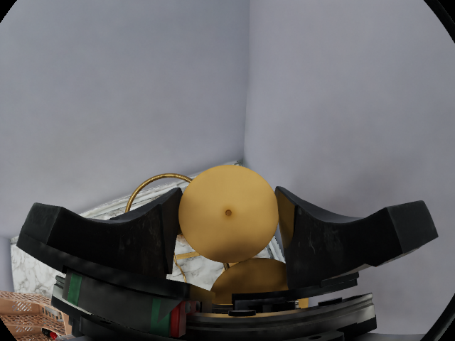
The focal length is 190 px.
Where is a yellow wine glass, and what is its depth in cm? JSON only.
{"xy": [239, 201], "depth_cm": 14.1}
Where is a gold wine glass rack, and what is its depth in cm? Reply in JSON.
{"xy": [176, 176], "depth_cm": 16.7}
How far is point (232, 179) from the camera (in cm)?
14.7
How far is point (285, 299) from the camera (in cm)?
6.2
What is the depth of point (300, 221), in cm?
9.4
